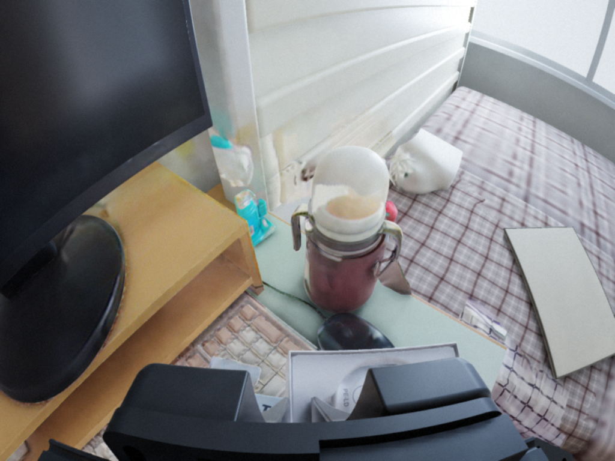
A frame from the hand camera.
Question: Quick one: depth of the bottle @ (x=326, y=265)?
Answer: 279 mm

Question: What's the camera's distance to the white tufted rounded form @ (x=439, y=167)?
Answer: 727 mm

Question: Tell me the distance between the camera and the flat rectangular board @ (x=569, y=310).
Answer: 507 mm

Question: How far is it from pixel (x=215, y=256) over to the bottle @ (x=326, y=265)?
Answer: 101 mm

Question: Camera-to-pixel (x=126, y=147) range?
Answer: 216 mm

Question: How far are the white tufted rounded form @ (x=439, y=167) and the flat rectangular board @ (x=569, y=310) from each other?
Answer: 498 mm

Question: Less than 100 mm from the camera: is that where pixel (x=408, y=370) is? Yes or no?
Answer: yes

